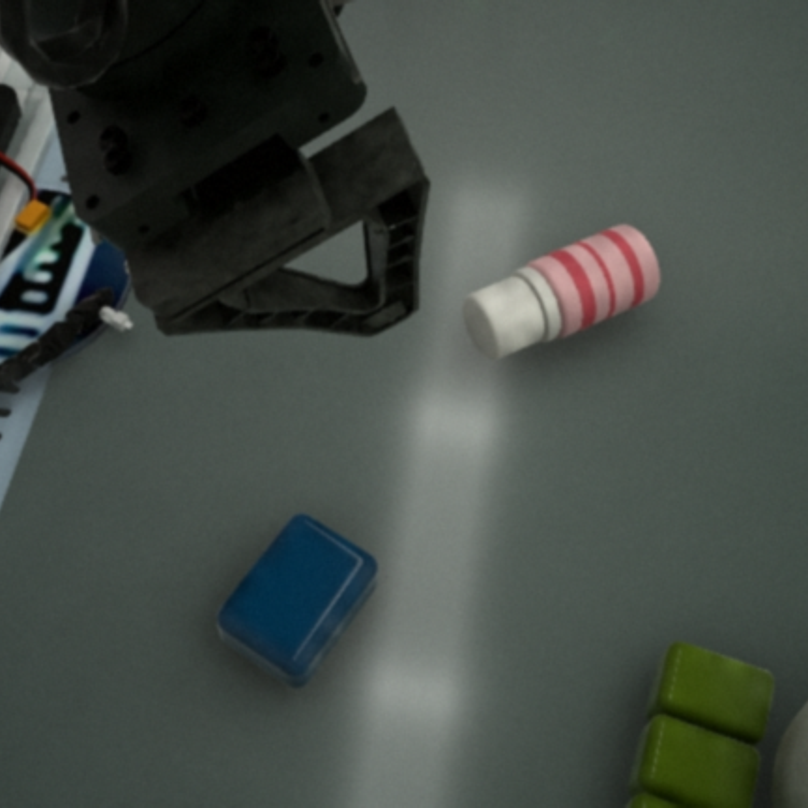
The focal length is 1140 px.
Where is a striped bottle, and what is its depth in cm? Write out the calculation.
Position in the image: (591, 274)
Endpoints: (467, 334), (654, 253)
Size in pixels = sqrt((654 - 467)**2 + (334 - 253)**2) = 204 px
Physical size ~ 7.7 cm
Distance from the camera = focal length * physical size / size in pixels = 1140 * 7.7 / 204 = 43.0 cm
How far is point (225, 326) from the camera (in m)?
0.271
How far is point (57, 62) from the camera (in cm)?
16.6
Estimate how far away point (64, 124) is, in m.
0.252
